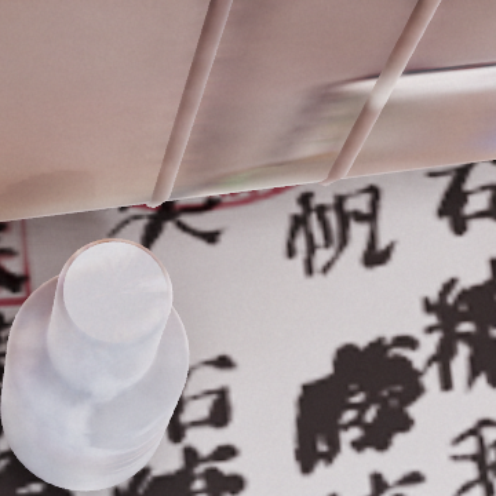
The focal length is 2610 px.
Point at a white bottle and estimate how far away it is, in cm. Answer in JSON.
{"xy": [98, 343], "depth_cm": 39.7}
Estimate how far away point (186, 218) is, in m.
0.49
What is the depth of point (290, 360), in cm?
48.9
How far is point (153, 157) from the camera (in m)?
0.44
